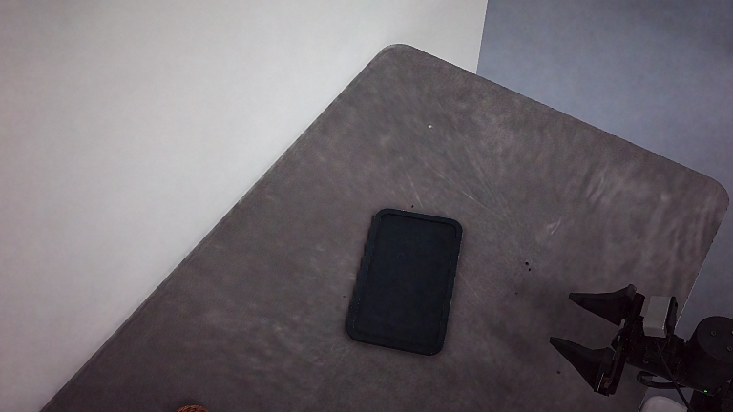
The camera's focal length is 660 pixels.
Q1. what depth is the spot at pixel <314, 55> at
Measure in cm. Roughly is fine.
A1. 126

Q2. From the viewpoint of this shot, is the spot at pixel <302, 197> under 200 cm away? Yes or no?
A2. yes

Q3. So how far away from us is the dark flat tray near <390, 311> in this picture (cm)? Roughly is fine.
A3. 112

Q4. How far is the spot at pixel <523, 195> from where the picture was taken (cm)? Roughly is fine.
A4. 125

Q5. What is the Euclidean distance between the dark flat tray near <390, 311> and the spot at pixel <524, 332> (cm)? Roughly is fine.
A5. 23

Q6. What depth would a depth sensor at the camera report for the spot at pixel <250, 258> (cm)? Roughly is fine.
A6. 119

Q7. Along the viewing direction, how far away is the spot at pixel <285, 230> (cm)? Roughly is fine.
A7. 122

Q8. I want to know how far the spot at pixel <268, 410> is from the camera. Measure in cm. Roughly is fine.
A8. 103

